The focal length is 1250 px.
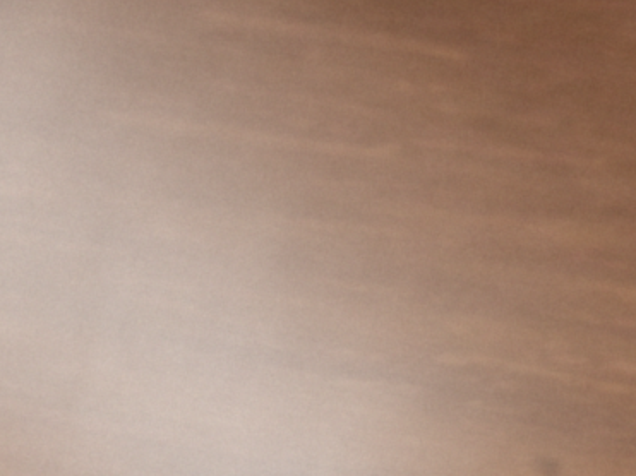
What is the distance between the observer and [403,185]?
0.541 ft

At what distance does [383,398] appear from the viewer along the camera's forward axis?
0.590 feet

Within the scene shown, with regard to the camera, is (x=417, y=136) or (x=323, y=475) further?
(x=323, y=475)

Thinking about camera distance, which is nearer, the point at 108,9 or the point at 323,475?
the point at 108,9

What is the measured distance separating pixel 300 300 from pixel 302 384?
14mm

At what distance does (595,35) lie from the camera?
15.3 cm

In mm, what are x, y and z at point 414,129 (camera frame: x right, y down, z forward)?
(12, -14, 161)

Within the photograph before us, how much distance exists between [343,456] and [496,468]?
0.074ft

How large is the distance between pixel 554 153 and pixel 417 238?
22mm

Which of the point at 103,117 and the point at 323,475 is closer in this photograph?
the point at 103,117

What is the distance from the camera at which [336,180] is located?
16.5 cm

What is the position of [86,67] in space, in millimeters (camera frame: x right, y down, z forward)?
(-30, -22, 162)

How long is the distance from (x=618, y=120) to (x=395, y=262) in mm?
35

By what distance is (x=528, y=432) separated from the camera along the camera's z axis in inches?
7.09

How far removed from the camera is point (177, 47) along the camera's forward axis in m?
0.16

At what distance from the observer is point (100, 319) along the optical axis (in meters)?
0.18

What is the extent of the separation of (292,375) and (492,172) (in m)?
0.04

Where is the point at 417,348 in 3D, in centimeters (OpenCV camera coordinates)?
(1.4, 1.6, 17.6)

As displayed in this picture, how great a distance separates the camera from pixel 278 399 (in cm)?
18.2

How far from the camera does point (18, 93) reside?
0.16 m

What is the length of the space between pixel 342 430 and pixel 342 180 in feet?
0.13
